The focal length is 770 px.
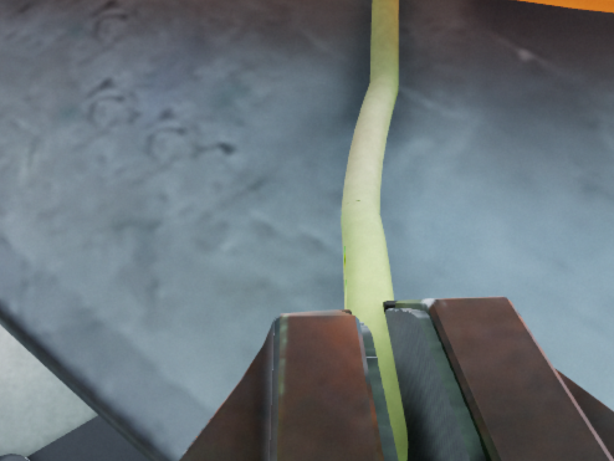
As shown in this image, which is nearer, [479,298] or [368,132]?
[479,298]

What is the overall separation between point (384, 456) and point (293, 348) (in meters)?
0.015

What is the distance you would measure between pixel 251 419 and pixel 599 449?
0.093 feet

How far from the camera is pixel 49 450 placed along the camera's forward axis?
868 millimetres

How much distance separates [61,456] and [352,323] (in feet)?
2.893

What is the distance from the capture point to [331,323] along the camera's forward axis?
66 mm

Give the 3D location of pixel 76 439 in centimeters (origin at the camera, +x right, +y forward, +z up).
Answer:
(-26.3, 87.3, -23.8)

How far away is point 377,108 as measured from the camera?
0.157 metres

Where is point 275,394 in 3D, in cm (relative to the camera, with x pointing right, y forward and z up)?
(-0.2, 5.5, -1.2)

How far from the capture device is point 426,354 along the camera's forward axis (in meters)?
0.062

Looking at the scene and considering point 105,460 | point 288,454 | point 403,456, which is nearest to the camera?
point 288,454

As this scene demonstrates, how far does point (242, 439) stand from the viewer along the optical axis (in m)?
0.061

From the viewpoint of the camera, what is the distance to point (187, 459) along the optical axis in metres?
0.059

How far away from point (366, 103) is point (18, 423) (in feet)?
2.772

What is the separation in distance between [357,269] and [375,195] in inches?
1.09

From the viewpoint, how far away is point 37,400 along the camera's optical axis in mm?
900

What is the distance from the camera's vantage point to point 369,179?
0.439 ft

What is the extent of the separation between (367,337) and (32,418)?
35.85 inches

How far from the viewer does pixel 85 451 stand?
866 mm

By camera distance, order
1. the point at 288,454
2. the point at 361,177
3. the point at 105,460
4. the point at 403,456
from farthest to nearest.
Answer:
the point at 105,460 → the point at 361,177 → the point at 403,456 → the point at 288,454

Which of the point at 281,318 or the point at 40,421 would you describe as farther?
the point at 40,421

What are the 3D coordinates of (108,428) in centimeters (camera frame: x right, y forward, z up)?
(-22.7, 87.8, -22.6)

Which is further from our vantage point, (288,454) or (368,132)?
(368,132)
